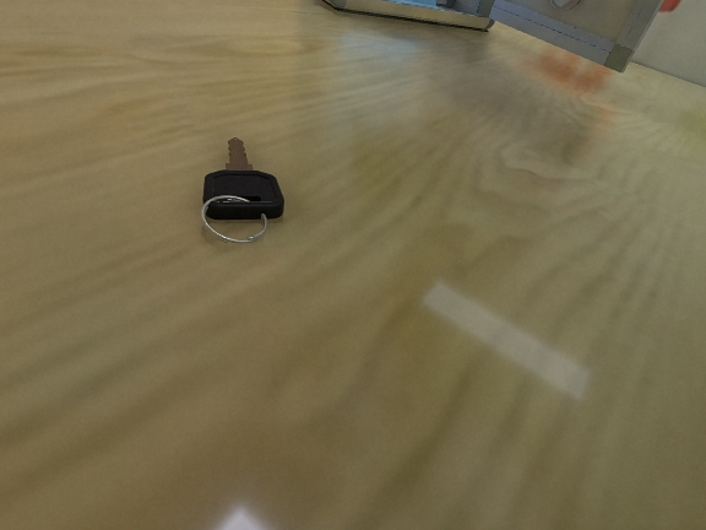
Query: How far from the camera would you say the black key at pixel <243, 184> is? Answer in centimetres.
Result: 12.2 cm from the camera.
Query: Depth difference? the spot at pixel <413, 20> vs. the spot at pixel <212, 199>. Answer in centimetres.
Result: The spot at pixel <413, 20> is farther by 27.1 cm.
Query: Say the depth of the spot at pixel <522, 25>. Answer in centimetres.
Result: I'd say 37.8 cm.
